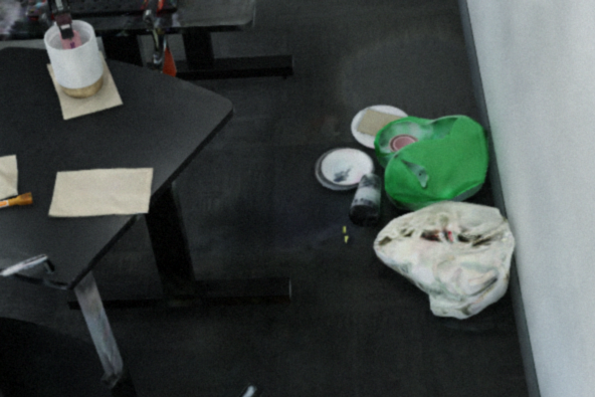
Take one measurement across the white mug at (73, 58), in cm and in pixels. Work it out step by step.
True span ≈ 8.8 cm
Edge pixels: (51, 64), (99, 53)
Span in the image = √((99 - 51)² + (64 - 53)²) = 49 px
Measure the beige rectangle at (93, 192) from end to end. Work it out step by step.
True span ≈ 16.5 cm
Edge pixels: (53, 193), (150, 191)
Span in the image = √((150 - 53)² + (193 - 191)²) = 97 px
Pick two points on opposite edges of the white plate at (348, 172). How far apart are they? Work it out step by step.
True span ≈ 15.7 cm
Edge pixels: (320, 166), (372, 166)
Span in the image = 372 - 320 = 52 px
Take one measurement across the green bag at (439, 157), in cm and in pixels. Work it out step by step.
True span ≈ 31.6 cm
Edge pixels: (384, 169), (488, 148)
Span in the image = √((488 - 384)² + (169 - 148)²) = 106 px
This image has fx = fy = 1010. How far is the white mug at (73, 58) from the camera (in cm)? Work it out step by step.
Depth = focal length · true span / span in the image = 1010 · 8.8 / 49 = 181.4 cm
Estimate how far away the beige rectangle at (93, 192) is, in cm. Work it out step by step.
Depth = focal length · true span / span in the image = 1010 · 16.5 / 97 = 171.8 cm
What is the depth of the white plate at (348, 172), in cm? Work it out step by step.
Depth = focal length · true span / span in the image = 1010 · 15.7 / 52 = 304.9 cm
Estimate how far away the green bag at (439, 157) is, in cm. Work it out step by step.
Depth = focal length · true span / span in the image = 1010 · 31.6 / 106 = 301.1 cm
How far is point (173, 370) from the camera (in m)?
2.668
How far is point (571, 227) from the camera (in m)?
1.990
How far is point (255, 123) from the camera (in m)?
3.243
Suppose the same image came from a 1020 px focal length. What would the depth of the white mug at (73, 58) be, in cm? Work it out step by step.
Depth = focal length · true span / span in the image = 1020 · 8.8 / 49 = 183.2 cm
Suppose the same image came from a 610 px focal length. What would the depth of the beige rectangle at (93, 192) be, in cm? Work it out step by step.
Depth = focal length · true span / span in the image = 610 · 16.5 / 97 = 103.8 cm
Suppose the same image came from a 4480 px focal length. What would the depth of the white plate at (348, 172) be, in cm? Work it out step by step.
Depth = focal length · true span / span in the image = 4480 · 15.7 / 52 = 1352.6 cm
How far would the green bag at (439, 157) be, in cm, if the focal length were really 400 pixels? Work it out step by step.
Depth = focal length · true span / span in the image = 400 · 31.6 / 106 = 119.2 cm
